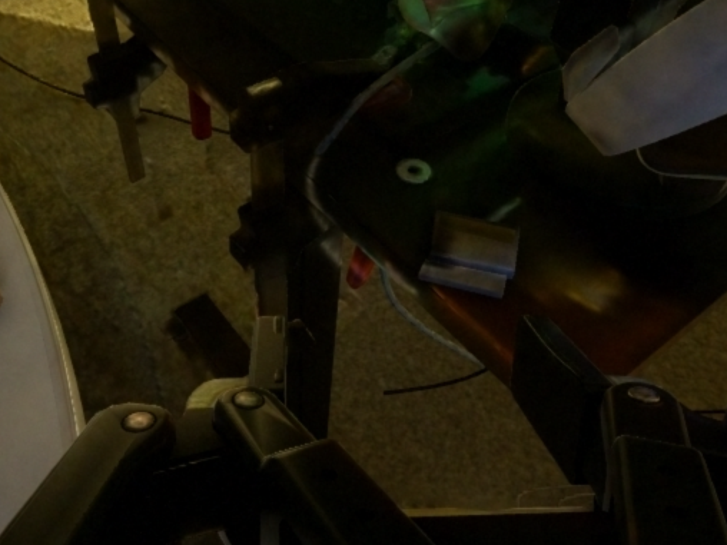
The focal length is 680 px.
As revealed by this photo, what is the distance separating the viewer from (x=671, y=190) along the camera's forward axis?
0.359 metres

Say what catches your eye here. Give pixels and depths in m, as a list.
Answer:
- metal bracket (454, 246): 0.333 m
- cord (339, 126): 0.372 m

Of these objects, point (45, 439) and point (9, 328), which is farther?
point (9, 328)

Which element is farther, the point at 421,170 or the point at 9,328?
the point at 421,170

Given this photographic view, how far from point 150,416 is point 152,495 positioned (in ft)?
0.040

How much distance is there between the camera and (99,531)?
0.090 metres

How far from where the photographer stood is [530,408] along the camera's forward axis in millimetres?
162

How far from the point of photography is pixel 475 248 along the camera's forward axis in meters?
0.333

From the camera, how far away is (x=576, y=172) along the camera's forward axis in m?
0.364

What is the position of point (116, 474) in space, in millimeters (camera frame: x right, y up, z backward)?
(-36, -29, -98)

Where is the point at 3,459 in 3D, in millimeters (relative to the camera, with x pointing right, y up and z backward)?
(-149, -78, -276)

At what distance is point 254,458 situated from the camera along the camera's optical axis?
0.339 feet

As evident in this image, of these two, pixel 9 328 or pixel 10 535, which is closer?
pixel 10 535

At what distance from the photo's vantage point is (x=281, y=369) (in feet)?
0.438

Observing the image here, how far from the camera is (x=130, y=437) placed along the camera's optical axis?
10.6cm

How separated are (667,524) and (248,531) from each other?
0.217 ft

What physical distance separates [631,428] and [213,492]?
69 millimetres
